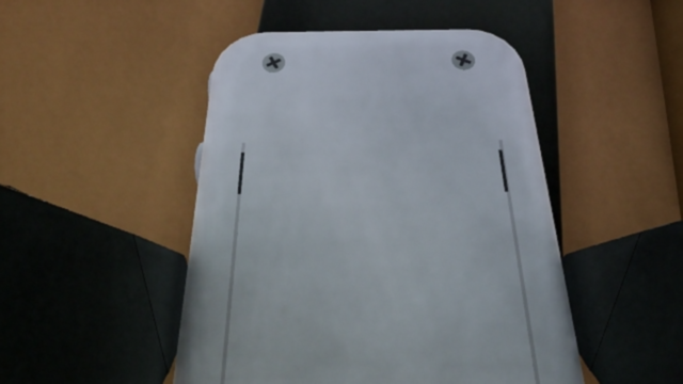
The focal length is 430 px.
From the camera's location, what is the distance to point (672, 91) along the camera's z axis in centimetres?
12.7

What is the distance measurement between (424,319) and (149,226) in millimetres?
82

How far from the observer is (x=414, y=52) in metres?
0.084

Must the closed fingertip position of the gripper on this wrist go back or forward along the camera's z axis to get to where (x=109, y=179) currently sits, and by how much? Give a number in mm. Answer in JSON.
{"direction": "forward", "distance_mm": 46}

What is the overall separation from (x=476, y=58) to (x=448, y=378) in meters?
0.058

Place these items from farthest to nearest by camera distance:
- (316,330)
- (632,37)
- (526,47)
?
(632,37), (526,47), (316,330)

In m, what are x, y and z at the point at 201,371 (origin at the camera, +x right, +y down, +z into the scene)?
(-0.021, 0.027, 0.064)

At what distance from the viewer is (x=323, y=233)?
71 millimetres

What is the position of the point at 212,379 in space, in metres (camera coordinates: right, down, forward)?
(-0.019, 0.028, 0.063)

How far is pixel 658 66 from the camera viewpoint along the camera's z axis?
134 millimetres

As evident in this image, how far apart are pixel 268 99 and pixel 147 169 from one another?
57mm

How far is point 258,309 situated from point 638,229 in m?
0.108

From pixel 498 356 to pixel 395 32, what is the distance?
63 mm

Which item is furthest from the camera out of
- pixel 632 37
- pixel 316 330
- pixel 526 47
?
pixel 632 37

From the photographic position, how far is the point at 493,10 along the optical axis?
0.114 metres

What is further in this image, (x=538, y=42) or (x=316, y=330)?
(x=538, y=42)

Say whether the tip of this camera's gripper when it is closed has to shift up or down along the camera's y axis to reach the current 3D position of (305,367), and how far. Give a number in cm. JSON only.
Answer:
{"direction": "down", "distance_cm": 1.7}

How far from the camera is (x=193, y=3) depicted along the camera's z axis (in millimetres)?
136

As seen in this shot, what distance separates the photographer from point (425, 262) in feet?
0.226

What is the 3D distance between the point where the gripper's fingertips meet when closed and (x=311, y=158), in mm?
19

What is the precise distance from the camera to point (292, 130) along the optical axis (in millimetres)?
78

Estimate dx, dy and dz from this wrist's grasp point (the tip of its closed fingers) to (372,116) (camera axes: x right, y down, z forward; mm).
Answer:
(0, -23, 6)

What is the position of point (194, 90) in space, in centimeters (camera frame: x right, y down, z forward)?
(-4.4, -3.0, 12.7)

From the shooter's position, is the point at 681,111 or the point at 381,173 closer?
the point at 381,173

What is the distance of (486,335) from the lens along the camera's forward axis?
0.065 m

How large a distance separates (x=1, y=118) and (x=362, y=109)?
4.25 inches

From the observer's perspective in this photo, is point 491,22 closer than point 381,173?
No
